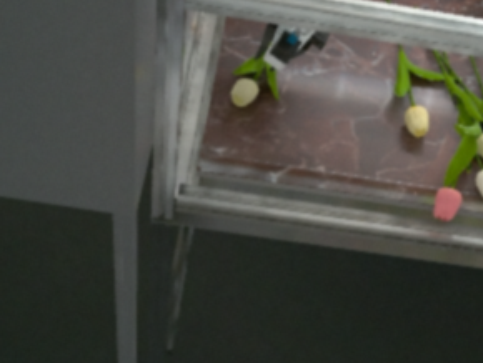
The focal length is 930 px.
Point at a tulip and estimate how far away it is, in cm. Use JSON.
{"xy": [443, 205], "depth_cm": 131.6}
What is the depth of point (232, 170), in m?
1.320
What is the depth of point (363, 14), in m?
0.997
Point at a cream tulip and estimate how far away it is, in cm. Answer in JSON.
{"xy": [413, 120], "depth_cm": 139.1}
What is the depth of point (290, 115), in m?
1.396
